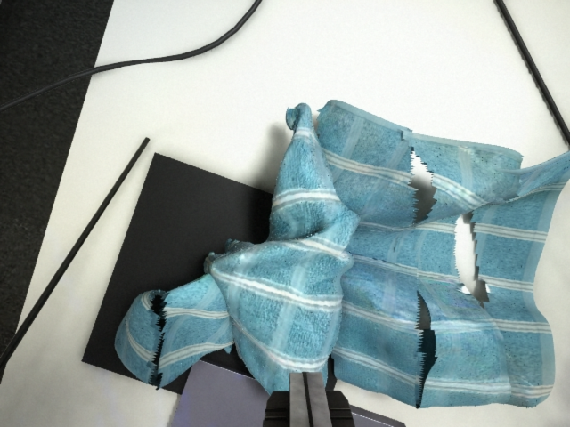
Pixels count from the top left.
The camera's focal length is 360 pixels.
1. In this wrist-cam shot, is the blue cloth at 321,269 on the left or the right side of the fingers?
With the gripper as reference, the blue cloth at 321,269 sits to the right.
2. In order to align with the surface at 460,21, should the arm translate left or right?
With respect to the fingers, the surface at 460,21 is located on the right.
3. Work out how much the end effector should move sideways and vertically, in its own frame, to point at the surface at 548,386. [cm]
The alignment correction needed for the surface at 548,386 in the tool frame is 22.8 cm right and 10.9 cm down.
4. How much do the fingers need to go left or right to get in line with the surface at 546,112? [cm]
The sideways correction needed to align the end effector with the surface at 546,112 is 28.4 cm right.
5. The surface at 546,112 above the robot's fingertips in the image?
Yes.
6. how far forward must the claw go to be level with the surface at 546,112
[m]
The approach depth from the fingertips to the surface at 546,112 is about 0.295 m.
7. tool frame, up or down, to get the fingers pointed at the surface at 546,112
To aim directly at the surface at 546,112, the end effector must shift, in its own frame, up.
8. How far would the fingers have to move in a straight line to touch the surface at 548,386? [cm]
The surface at 548,386 sits 32.0 cm from the gripper's fingertips.
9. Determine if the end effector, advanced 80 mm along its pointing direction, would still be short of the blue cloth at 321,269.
yes
